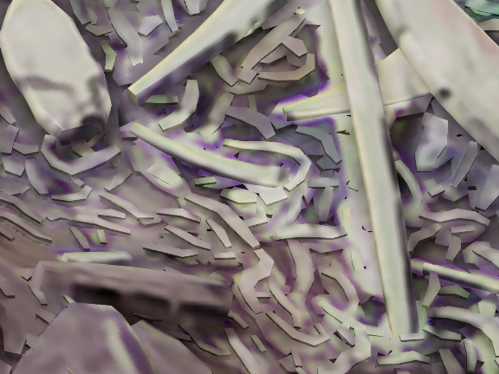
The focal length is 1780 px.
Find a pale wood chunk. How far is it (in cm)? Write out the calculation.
Pixel: (58, 47)
Endpoints: (19, 89), (89, 48)
Size in pixels = √((89 − 19)² + (89 − 48)²) = 81 px
True size ≈ 2.9 cm
Depth = focal length × true size ÷ size in pixels = 1780 × 2.9 ÷ 81 = 63.7 cm
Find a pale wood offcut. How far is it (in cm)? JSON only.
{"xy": [488, 88], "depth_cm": 61.8}
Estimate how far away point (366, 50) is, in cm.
63.0
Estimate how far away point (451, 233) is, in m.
0.592
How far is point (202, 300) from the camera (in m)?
0.541
